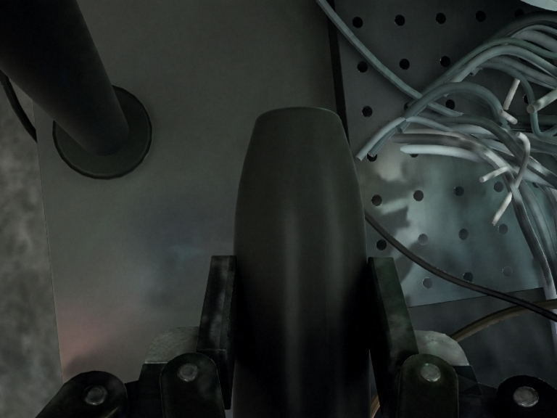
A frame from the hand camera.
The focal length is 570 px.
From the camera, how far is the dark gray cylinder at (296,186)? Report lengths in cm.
15.1 cm
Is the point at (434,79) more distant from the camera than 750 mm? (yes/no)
No
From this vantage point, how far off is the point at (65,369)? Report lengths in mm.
308 mm
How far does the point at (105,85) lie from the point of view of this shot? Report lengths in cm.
20.3 cm
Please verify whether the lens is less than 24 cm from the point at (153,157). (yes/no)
No
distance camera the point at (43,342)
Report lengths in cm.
106.1 cm
